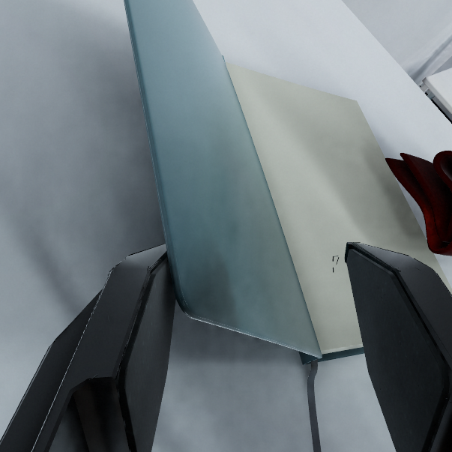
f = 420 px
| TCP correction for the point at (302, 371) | 26 millimeters to the right and 113 millimeters down |
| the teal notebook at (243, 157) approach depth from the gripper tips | 109 millimeters |
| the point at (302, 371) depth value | 217 millimeters |
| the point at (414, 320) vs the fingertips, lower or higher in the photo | lower |
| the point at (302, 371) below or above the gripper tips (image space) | below |
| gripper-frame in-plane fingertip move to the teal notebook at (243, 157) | 4 millimeters to the left and 17 millimeters down |
